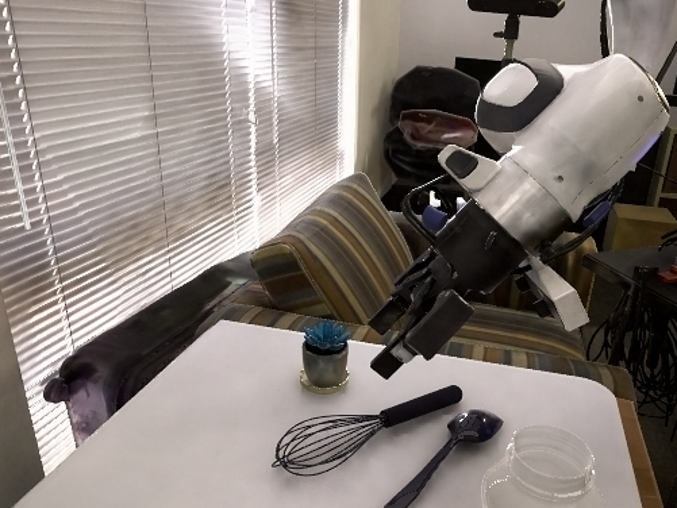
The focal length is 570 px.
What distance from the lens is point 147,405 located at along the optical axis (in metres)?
0.722

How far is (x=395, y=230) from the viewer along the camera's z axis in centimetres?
150.1

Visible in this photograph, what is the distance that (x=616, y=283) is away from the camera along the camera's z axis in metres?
0.975

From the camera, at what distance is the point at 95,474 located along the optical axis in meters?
0.613

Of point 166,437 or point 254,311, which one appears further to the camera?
point 254,311

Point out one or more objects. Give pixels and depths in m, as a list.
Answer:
- black whisk (412, 410): 0.671 m
- dark serving spoon (469, 430): 0.632 m
- blue succulent (327, 346): 0.727 m

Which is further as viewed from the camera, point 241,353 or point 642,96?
point 241,353

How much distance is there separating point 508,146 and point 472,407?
349mm

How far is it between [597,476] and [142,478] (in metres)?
0.488

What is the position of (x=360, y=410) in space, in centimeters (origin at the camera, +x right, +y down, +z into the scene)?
(2.9, 19.6, 71.0)

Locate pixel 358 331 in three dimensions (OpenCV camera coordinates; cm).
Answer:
(3.9, 13.7, 99.7)

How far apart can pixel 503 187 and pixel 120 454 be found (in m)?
0.497

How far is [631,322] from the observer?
96.5cm

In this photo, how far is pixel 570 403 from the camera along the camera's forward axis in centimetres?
71.8

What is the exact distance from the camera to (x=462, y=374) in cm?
78.1

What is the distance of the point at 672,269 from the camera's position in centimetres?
92.5

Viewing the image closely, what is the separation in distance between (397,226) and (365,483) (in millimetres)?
1048

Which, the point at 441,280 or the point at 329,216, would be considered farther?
the point at 329,216
